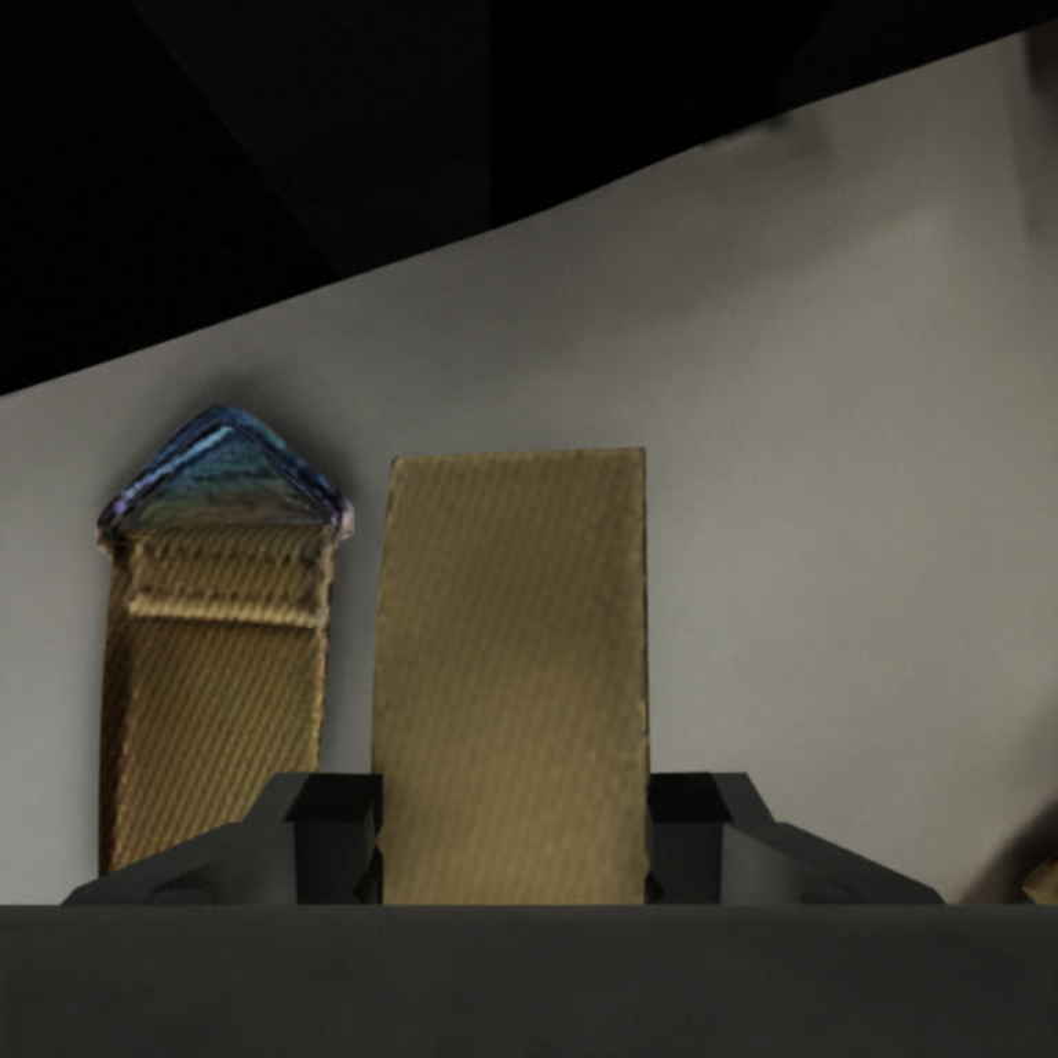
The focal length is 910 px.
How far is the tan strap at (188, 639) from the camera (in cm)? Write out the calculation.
True span: about 4.1 cm
Endpoints: (104, 640), (329, 638)
Apparent span = sqrt((329 - 104)^2 + (640 - 638)^2) = 225 px
Depth = focal length * true span / apparent span = 910 * 4.1 / 225 = 16.6 cm
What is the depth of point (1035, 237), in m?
0.181
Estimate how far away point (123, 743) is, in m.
0.170
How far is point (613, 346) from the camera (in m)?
0.178
